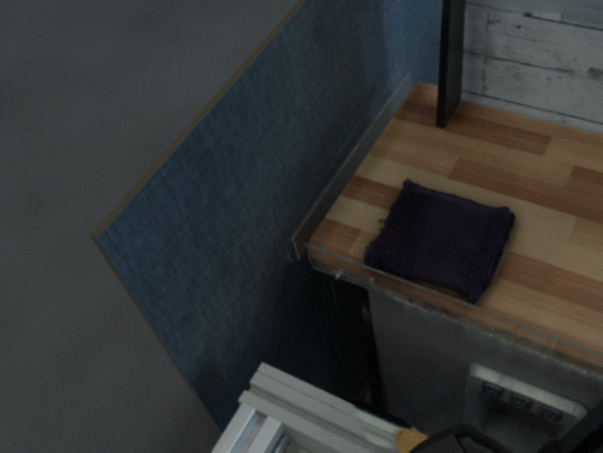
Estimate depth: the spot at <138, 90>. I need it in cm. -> 168.4 cm
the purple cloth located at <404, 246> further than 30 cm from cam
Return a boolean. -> true
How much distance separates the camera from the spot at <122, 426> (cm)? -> 113.0 cm
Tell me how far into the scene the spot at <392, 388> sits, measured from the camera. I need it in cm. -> 82.7 cm
